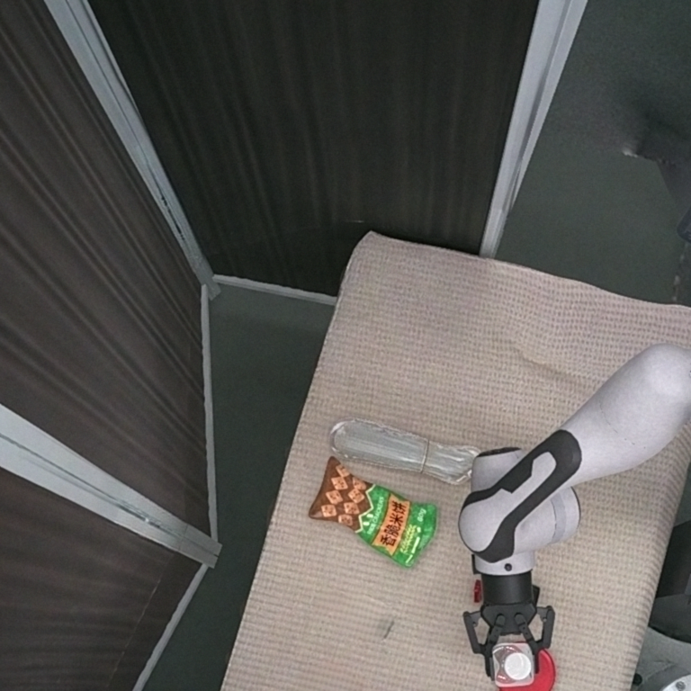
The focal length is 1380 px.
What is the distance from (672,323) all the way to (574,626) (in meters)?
0.527

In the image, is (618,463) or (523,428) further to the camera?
(523,428)

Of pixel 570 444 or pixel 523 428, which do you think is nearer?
pixel 570 444

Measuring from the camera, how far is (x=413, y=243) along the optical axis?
2351 millimetres

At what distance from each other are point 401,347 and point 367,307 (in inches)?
3.55

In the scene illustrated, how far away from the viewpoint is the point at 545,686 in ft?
7.132

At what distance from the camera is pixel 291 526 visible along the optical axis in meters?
2.252

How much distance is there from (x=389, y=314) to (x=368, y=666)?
0.577 m

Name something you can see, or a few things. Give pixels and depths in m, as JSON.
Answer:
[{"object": "white cap", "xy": [512, 666], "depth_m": 1.949}]

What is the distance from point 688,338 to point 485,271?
0.354 metres

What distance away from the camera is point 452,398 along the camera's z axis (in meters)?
2.287

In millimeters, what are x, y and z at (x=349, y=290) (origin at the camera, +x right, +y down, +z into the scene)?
(7, -93, 2332)

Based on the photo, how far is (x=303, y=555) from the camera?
2.241 metres

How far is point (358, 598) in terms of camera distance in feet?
7.295

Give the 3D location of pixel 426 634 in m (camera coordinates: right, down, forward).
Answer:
(0.129, 0.462, 2.208)

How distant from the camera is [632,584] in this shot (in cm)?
221.3

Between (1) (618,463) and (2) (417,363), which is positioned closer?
(1) (618,463)

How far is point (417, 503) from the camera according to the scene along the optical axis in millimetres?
2253
